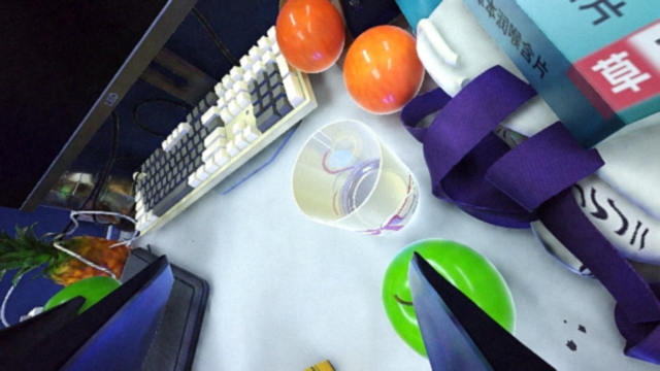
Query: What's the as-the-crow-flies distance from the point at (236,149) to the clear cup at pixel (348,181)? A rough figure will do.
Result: It comes to 17cm.
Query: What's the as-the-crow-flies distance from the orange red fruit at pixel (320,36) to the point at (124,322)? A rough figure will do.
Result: It comes to 27cm.
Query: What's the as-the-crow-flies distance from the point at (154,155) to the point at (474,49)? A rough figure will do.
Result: It comes to 53cm.
